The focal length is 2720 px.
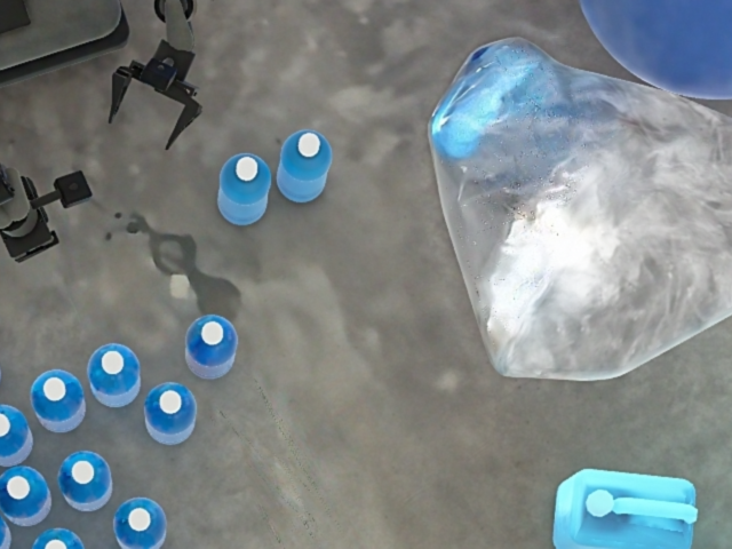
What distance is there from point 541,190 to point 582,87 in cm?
19.3

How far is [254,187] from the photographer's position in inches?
159.08

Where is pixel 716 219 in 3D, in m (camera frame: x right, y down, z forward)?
(0.528, -0.084, 4.099)

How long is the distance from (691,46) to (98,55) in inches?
36.04

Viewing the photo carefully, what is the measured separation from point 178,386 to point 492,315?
504 millimetres

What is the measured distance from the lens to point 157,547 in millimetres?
4087

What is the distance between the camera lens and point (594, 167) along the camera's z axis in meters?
4.14

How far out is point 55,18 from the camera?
408.4cm

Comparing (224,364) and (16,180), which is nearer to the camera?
(16,180)

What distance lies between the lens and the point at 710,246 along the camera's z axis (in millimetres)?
4060

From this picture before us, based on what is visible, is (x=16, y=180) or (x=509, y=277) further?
(x=509, y=277)

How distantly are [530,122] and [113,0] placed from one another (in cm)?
66.0

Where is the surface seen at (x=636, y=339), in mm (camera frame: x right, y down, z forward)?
(403, 96, 4053)

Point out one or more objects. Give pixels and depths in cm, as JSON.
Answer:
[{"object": "blue bottle", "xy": [119, 389], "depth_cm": 399.4}, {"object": "clear plastic bag", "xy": [554, 243], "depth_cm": 412.2}]

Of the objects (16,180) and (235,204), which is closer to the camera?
(16,180)

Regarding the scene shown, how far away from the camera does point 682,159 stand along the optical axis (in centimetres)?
414.5

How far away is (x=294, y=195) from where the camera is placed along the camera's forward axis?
4.22m

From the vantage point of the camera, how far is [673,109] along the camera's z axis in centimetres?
419.7
